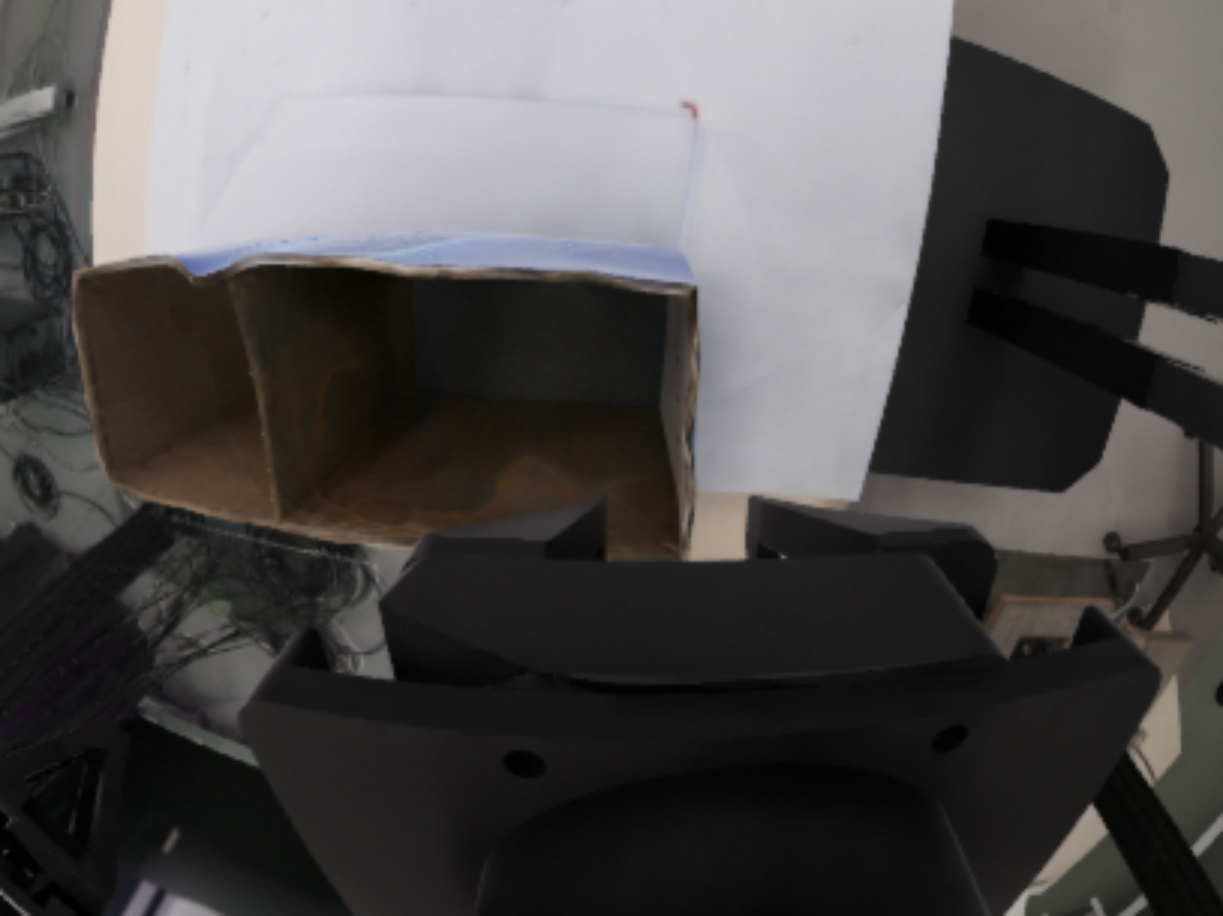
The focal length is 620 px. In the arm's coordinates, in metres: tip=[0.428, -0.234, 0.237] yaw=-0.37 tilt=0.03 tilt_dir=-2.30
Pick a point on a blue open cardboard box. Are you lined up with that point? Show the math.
Blue open cardboard box: pixel (295, 343)
Where the gripper would land: (659, 343)
Error right in the picture ≈ -0.139 m
Error up in the picture ≈ 0.032 m
Picture right, in the arm's axes = (cos(yaw), sin(yaw)) = (cos(-0.37), sin(-0.37)) = (0.932, -0.362)
Picture up, in the arm's axes = (-sin(yaw), cos(yaw)) = (0.362, 0.932)
Move = error right × picture right + error up × picture up = -0.139 × (0.932, -0.362) + 0.032 × (0.362, 0.932) = (-0.118, 0.080) m
Goal = tip + move = (0.428, -0.234) + (-0.118, 0.080) = (0.310, -0.154) m
Length of the move = √((-0.118)² + 0.080²) = 0.143 m
Lined up (within 0.02 m)? 0.143 ≥ 0.02, so no
